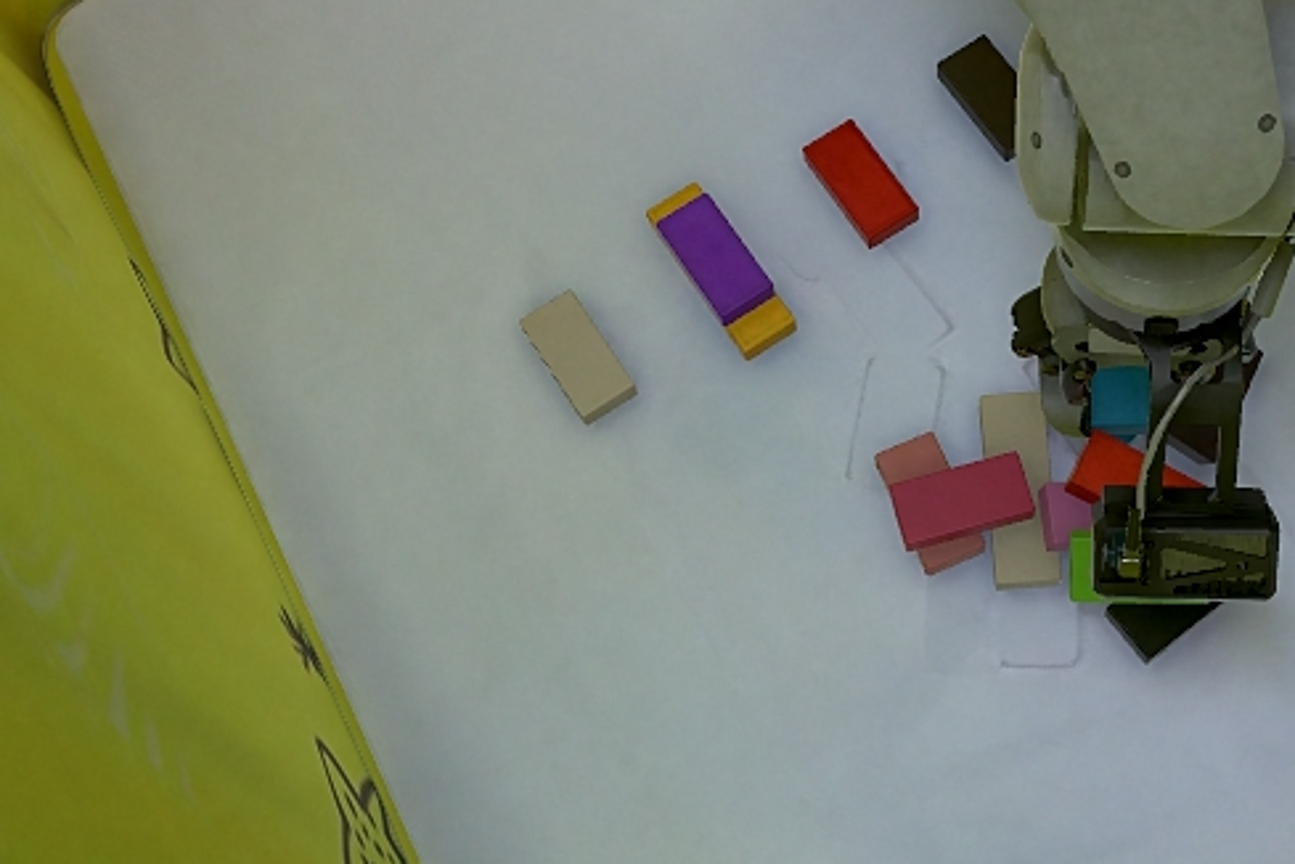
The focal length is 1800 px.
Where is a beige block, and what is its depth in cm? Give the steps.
Pixel: (581, 356)
Edge pixels: (543, 304), (613, 410)
Size in pixels = √((613 - 543)² + (410 - 304)²) = 127 px
Real size ≈ 6.2 cm
Distance from the camera = focal length · real size / size in pixels = 1800 · 6.2 / 127 = 87.9 cm
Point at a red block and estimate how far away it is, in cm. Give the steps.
Pixel: (864, 173)
Edge pixels: (824, 135), (897, 233)
Size in pixels = √((897 - 824)² + (233 - 135)²) = 122 px
Real size ≈ 6.1 cm
Distance from the camera = focal length · real size / size in pixels = 1800 · 6.1 / 122 = 90.0 cm
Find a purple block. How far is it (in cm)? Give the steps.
Pixel: (687, 226)
Edge pixels: (679, 207), (751, 310)
Size in pixels = √((751 - 679)² + (310 - 207)²) = 126 px
Real size ≈ 6.2 cm
Distance from the camera = focal length · real size / size in pixels = 1800 · 6.2 / 126 = 88.6 cm
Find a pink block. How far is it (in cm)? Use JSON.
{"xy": [1057, 531], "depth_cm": 78.8}
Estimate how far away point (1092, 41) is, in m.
0.507
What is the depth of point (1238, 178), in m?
0.523
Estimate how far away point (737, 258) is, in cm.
84.2
